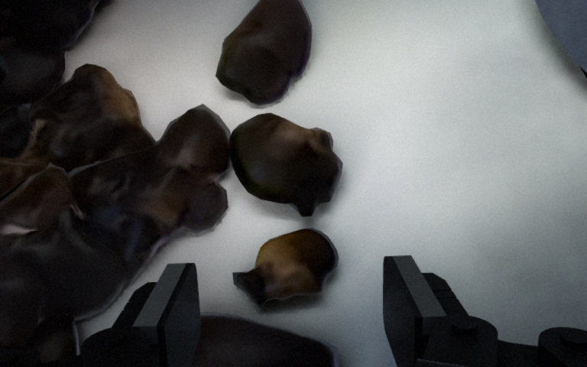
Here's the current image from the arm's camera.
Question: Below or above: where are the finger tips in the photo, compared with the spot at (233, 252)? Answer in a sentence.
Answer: The finger tips appear below the spot at (233, 252) in the photo.

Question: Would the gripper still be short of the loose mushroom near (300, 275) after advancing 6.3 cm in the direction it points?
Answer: no

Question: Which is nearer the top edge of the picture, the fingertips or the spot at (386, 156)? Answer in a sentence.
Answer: The spot at (386, 156) is closer to the top edge than the fingertips.

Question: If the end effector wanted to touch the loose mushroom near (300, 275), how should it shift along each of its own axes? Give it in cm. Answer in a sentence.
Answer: The TCP reaches the loose mushroom near (300, 275) after a tool-frame translation of 0.3 cm to the right, 1.1 cm down and 4.2 cm forward.

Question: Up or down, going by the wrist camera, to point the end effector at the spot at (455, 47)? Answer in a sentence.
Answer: It's up.

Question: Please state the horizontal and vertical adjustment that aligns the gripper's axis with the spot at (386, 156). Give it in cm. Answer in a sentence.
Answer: I'd say 3.8 cm to the right and 2.1 cm up.

